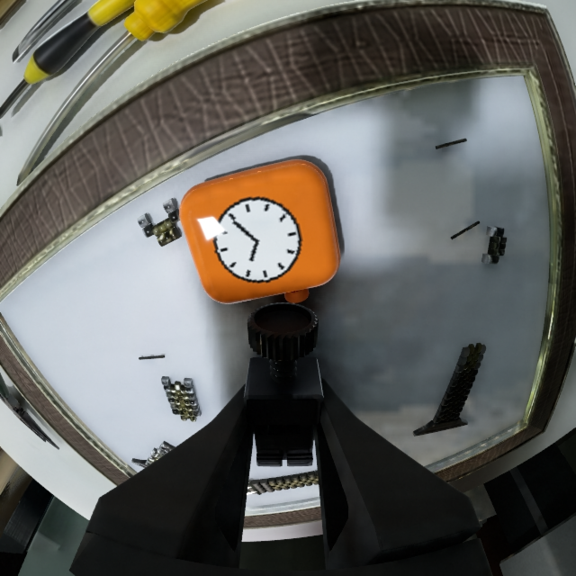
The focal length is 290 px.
The depth of the watch band near column 473, row 359 exceeds that of the spot at column 179, row 95 by 4.2 cm.
Seen from the camera, the orange watch near column 237, row 230 lies at a depth of 7.1 cm.
The watch band near column 473, row 359 and the orange watch near column 237, row 230 sit about 10.7 cm from each other.
Between the spot at column 425, row 175 and the spot at column 37, row 337, the one lying at greater depth is the spot at column 37, row 337.
